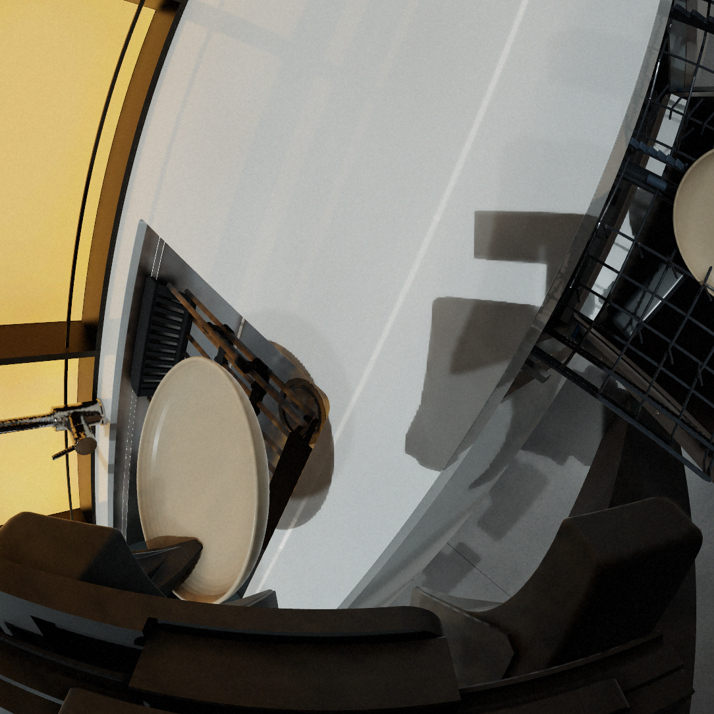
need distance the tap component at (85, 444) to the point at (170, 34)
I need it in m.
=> 0.67
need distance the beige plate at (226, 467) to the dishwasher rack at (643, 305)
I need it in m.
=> 0.51
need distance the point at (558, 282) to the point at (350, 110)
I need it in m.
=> 0.19
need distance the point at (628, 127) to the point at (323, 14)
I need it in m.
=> 0.26
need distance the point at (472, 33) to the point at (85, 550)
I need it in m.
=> 0.30
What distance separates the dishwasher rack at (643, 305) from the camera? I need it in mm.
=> 450
